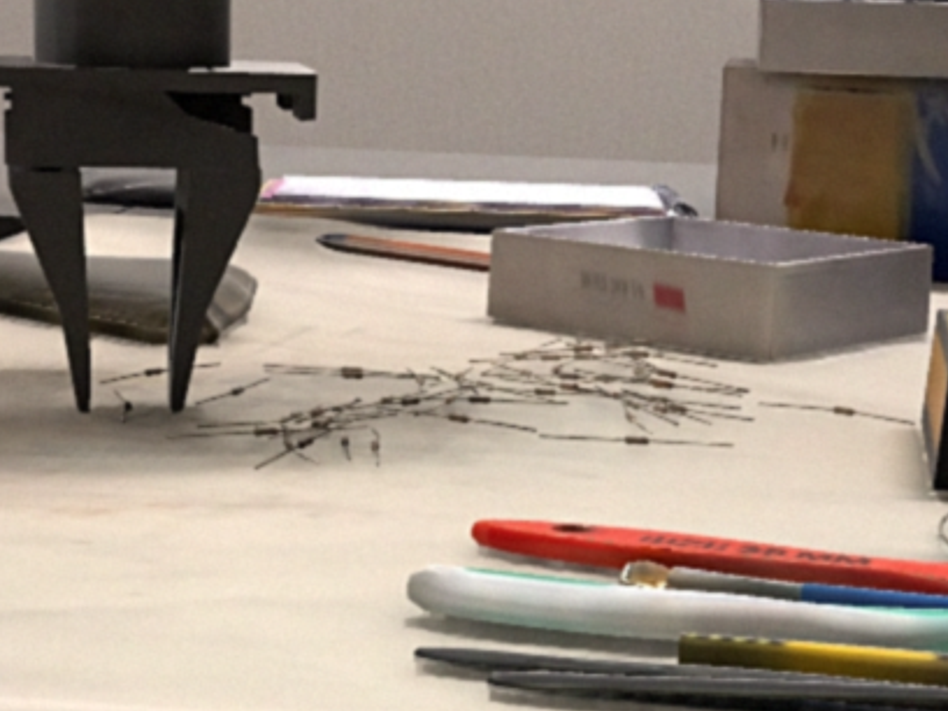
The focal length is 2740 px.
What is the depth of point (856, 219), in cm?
118.8
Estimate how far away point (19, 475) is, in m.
0.71
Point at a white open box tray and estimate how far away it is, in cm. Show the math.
Location: (642, 270)
Edges: (490, 259), (929, 311)
Apparent span = sqrt((929 - 490)^2 + (311 - 259)^2) = 442 px
Real span: about 16.6 cm
Distance from the camera = focal length * real span / apparent span = 2740 * 16.6 / 442 = 102.9 cm
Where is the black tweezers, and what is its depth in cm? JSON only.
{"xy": [788, 695], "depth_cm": 50.6}
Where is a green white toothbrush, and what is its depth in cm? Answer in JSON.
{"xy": [503, 600], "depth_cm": 56.2}
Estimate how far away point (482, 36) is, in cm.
256.9
